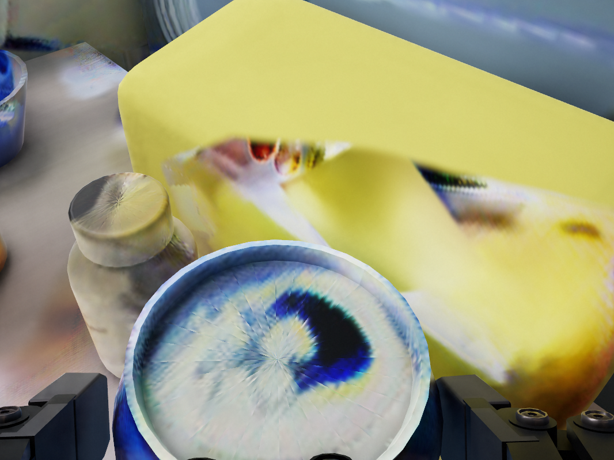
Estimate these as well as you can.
Point column 193, row 130 — how far ahead of the fingertips along the approach axis (cm)? A rough figure will do. Return JSON. -> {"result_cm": 9}
Point column 193, row 130, left of the hand or right of it? Return JSON. -> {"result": "left"}
If the end effector travels 6 cm straight along where it's pointed, does it stop short of point column 293, row 118? Return JSON. -> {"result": true}
For alignment with point column 293, row 118, how should the TCP move across and up or down in its own frame (cm)? A rough figure will do. Return JSON. Positive means right and up. -> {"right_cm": 1, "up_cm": 7}
